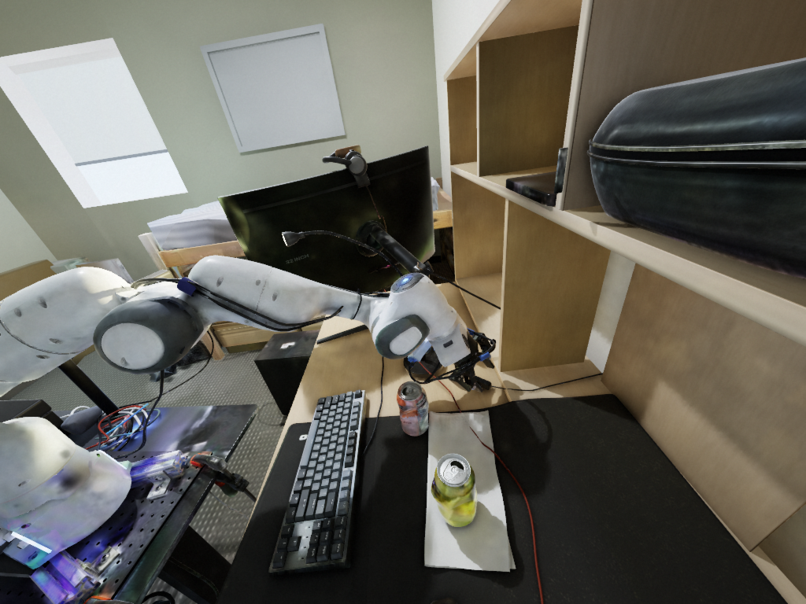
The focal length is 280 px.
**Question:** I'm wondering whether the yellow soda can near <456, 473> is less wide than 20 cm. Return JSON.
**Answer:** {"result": true}

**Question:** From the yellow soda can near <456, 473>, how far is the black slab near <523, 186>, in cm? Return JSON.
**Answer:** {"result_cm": 46.8}

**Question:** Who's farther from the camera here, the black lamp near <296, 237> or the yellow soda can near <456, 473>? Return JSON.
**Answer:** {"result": "black lamp"}

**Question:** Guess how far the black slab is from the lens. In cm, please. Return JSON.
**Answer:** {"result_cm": 44.3}

